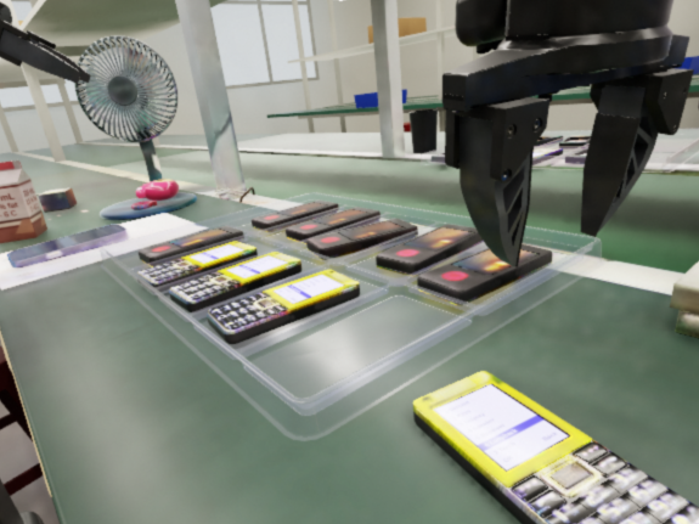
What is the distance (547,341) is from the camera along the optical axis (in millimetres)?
320

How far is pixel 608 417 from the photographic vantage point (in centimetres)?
24.3

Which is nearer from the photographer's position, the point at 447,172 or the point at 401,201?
the point at 401,201

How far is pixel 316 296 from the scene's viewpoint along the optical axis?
0.397 m

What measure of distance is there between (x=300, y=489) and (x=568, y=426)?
13.3cm

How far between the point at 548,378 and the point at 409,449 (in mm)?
104

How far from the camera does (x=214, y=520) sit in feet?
0.674

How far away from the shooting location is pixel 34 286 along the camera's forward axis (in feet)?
1.815

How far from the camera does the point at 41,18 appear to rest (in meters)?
1.637

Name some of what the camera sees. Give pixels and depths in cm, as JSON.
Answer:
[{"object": "grey desk fan", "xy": [134, 85], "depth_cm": 89.2}, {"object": "white paper sheet", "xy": [1, 269], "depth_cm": 62.9}]

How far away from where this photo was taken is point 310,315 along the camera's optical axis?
15.41 inches

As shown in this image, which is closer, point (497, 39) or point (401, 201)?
point (497, 39)

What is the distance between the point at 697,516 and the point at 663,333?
17.3 cm

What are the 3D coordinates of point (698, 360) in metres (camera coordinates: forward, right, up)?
(0.282, 0.213, -0.061)

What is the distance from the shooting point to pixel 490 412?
0.236 meters

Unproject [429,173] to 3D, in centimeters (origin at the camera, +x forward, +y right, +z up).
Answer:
(100.2, 16.9, 18.5)

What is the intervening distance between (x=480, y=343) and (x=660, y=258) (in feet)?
0.822

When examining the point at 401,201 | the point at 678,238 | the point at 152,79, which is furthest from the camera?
the point at 152,79
